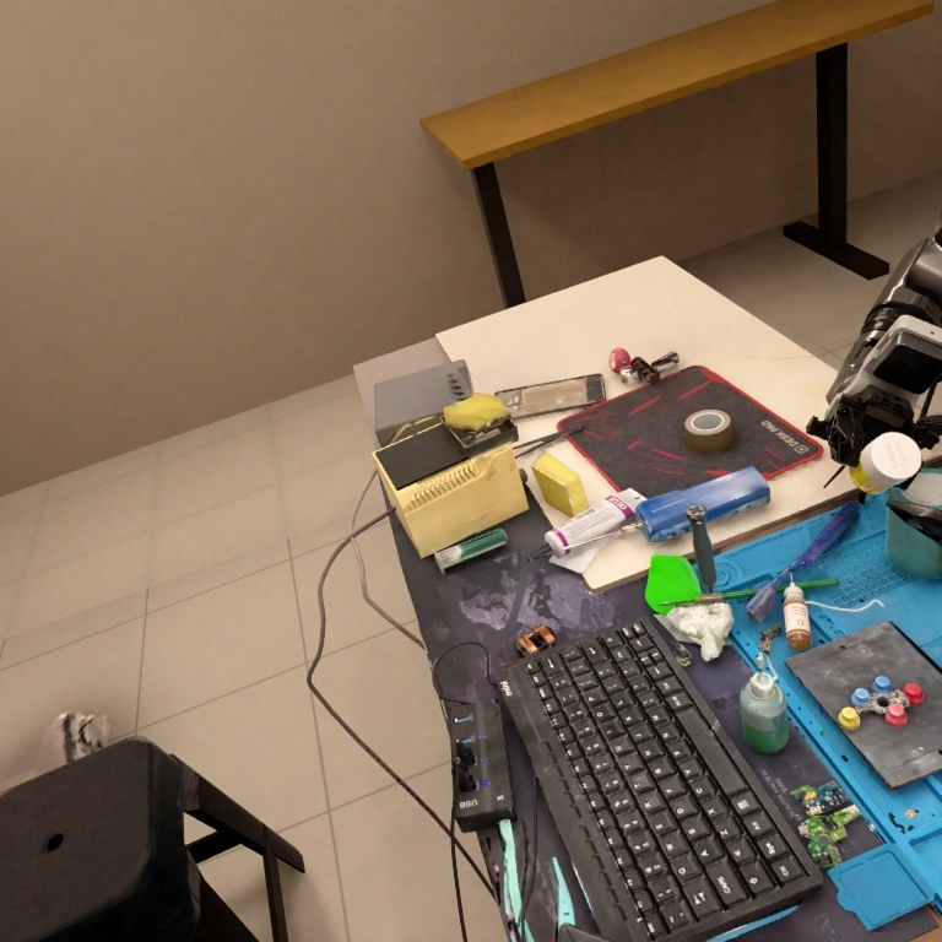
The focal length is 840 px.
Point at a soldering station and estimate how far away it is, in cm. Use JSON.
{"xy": [429, 474], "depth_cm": 88.5}
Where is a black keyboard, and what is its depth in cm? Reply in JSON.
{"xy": [608, 698], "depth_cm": 69.3}
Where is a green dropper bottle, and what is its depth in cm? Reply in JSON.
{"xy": [769, 723], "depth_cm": 60.6}
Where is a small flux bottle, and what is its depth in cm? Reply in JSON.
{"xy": [795, 635], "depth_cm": 68.6}
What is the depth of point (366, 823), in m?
1.52
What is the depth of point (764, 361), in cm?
104.6
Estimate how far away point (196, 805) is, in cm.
121.7
